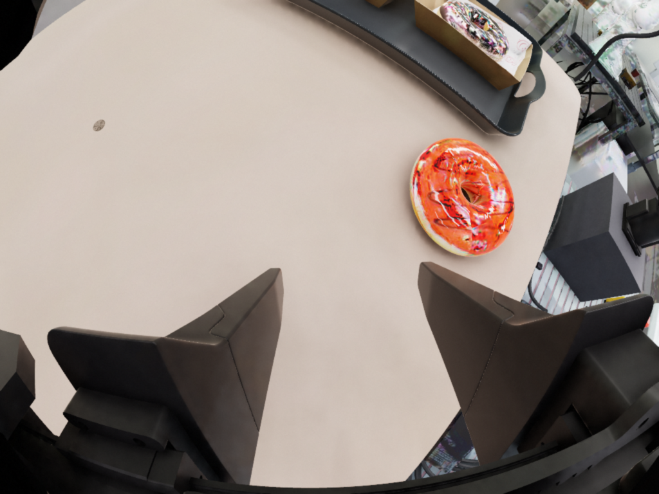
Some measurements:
1. The brown cardboard box located at 470,53 or the red glazed donut located at 494,216: which one is nearer the camera?
The red glazed donut is closest.
2. What depth does the camera see the spot at 205,48 at?
Estimated at 0.216 m.
3. the spot at 82,267 further from lens than the spot at 277,85
(yes/no)
no
4. 0.37 m — is the spot at 293,472 closer than that to the camera? (yes/no)
yes
